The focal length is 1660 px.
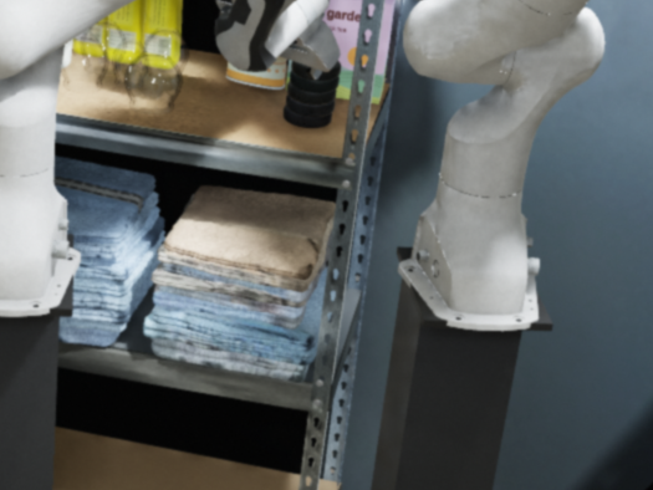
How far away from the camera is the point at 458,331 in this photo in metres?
2.200

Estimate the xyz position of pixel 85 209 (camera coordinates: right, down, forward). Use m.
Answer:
(-0.392, -0.058, 2.697)

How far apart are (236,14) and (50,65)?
324 millimetres

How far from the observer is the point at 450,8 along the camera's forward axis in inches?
79.57

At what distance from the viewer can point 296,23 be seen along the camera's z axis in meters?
2.337

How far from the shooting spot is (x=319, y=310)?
2737 millimetres

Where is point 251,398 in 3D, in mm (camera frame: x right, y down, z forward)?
(-124, 255, 2755)

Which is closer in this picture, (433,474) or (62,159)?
(433,474)

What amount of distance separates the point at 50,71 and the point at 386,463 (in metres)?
0.753

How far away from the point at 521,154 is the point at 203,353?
2.622ft

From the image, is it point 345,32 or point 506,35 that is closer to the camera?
point 506,35

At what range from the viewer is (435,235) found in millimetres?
2159

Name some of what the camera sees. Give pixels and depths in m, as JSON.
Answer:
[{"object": "folded towel", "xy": [197, 357], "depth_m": 2.723}]

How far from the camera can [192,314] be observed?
268.4 centimetres

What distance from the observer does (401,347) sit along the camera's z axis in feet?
7.550

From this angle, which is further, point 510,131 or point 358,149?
point 358,149

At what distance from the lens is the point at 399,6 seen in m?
2.796

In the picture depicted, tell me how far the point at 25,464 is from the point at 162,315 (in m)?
0.523
